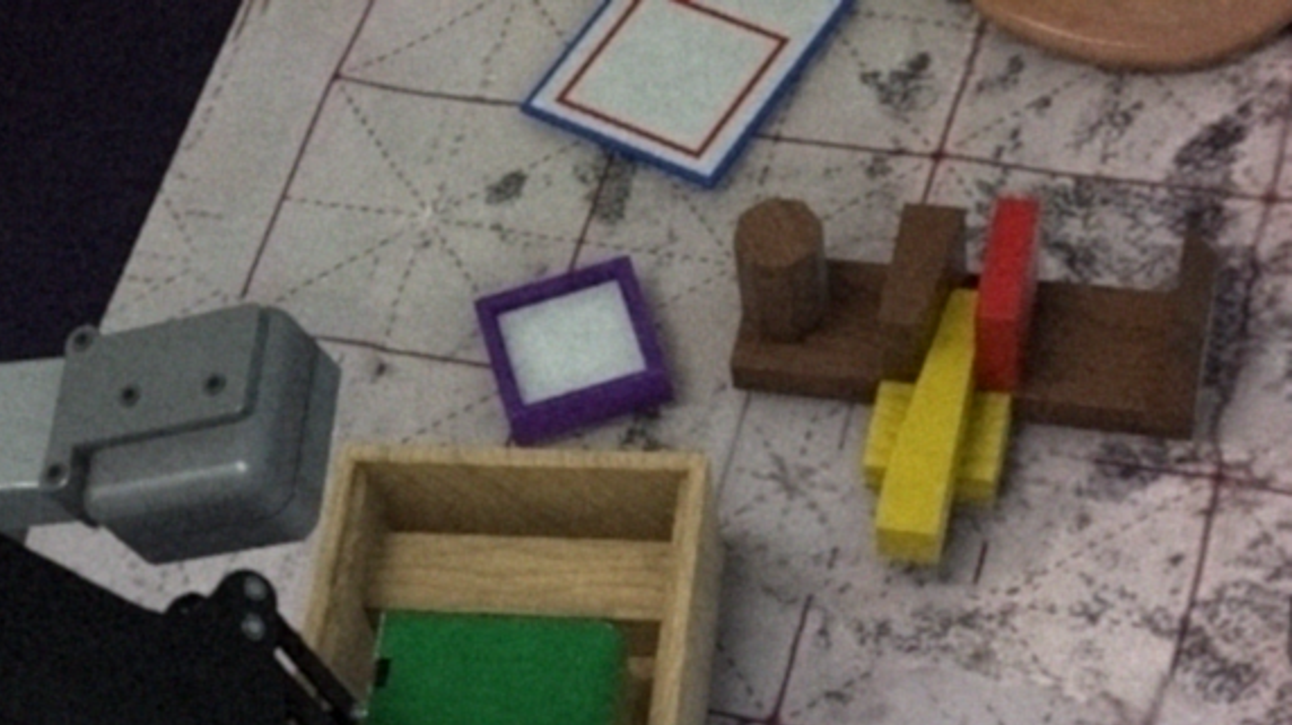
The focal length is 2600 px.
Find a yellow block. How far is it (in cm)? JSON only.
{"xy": [933, 466], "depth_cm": 71.7}
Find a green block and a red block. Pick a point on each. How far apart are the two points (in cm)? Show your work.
Green block: pixel (450, 683), depth ~ 69.5 cm
Red block: pixel (1010, 333), depth ~ 71.7 cm
Gap across the image ~ 18.2 cm
Depth gap = 71.7 - 69.5 = 2.2 cm
Straight-line distance = sqrt(gap across the image**2 + depth gap**2) = sqrt(18.2**2 + 2.2**2) = 18.3 cm
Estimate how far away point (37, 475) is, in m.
0.504
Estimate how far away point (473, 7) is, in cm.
87.6
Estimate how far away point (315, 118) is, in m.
0.864
